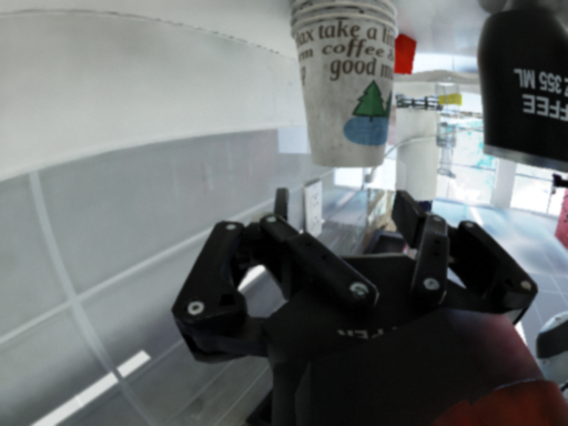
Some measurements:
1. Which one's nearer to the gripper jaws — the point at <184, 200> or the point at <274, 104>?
the point at <184, 200>
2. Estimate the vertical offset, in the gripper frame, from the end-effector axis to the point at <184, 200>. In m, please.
down by 0.029 m
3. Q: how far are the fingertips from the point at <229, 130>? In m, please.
roughly 0.154 m
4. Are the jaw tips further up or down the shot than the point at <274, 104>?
down
